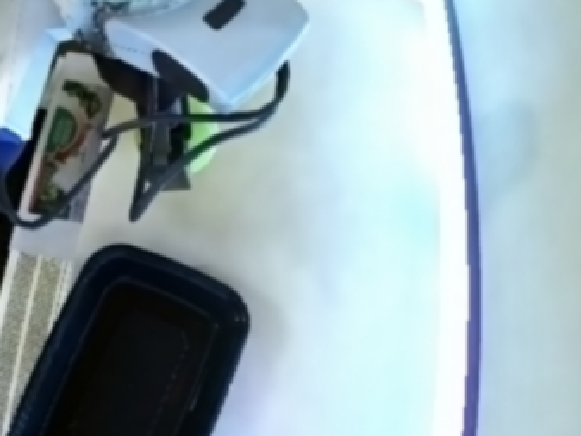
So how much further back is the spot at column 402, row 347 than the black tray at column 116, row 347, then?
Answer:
80 mm
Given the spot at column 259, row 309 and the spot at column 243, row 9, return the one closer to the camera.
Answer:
the spot at column 243, row 9
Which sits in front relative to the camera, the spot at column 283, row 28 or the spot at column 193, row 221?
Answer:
the spot at column 283, row 28
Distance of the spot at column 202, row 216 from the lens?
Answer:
514 mm
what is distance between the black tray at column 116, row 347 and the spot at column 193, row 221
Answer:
139 mm
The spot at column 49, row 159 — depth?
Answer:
656 mm
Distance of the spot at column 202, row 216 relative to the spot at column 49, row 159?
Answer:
280 mm
